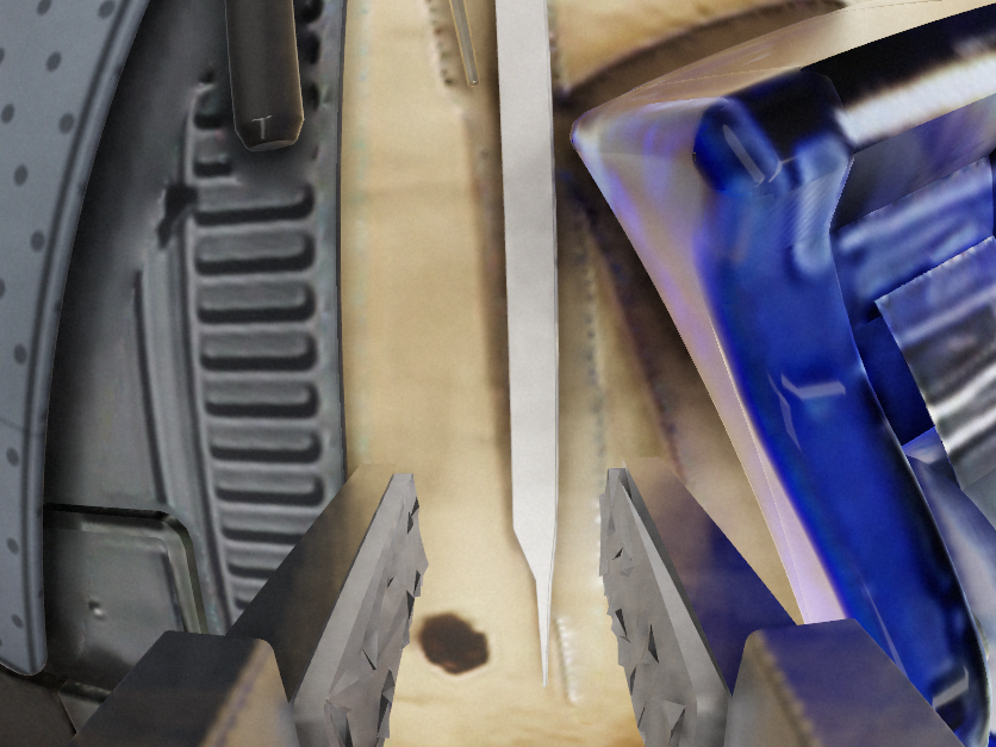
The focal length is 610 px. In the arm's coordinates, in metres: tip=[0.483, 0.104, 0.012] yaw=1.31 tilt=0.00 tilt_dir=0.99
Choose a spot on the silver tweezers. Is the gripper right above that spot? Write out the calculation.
Silver tweezers: at (515, 20)
Spot straight below the gripper: (511, 479)
Offset right in the picture ≈ 0.003 m
Offset up in the picture ≈ 0.060 m
Picture right, in the arm's axes = (cos(yaw), sin(yaw)) = (cos(1.31), sin(1.31)) = (0.258, 0.966)
Picture up, in the arm's axes = (-sin(yaw), cos(yaw)) = (-0.966, 0.258)
Move = offset right × picture right + offset up × picture up = 0.003 × (0.258, 0.966) + 0.060 × (-0.966, 0.258) = (-0.057, 0.018) m
New position = tip + move = (0.483, 0.104) + (-0.057, 0.018) = (0.426, 0.122) m
Distance to move = √((-0.057)² + 0.018²) = 0.060 m
Lined up (within 0.02 m)? 0.060 ≥ 0.02, so no
